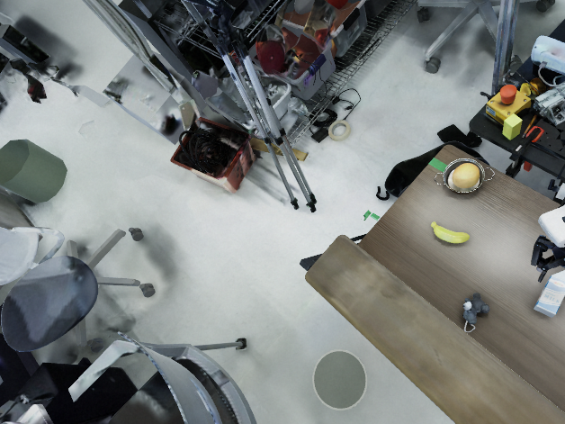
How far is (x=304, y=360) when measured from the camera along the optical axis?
1763 millimetres

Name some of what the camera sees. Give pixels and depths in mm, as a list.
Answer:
- cable basket (213, 151): 2156 mm
- blue white milk carton (553, 291): 857 mm
- chair (51, 307): 1747 mm

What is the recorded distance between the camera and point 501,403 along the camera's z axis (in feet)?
2.45

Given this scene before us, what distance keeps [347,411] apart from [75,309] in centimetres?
117.3

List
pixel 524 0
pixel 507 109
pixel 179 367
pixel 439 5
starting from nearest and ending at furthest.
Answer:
pixel 507 109, pixel 179 367, pixel 524 0, pixel 439 5

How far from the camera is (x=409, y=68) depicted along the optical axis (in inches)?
83.64

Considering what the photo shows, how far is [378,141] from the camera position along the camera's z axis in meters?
2.03

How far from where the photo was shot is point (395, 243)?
107.6 centimetres

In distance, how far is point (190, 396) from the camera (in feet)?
3.72

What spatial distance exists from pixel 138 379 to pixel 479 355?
1764mm

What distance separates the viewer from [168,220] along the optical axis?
2.38 metres

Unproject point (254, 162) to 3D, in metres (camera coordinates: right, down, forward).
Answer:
(-0.156, -0.275, 2.294)

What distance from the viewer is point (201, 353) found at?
146.3cm

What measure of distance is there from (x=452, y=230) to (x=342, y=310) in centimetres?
36.0

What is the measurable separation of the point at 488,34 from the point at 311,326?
167.2 centimetres

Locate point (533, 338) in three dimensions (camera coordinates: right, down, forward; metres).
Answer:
(0.551, 0.278, 0.872)

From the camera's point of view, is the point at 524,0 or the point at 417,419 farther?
the point at 524,0

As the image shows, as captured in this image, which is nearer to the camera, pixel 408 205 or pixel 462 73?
pixel 408 205
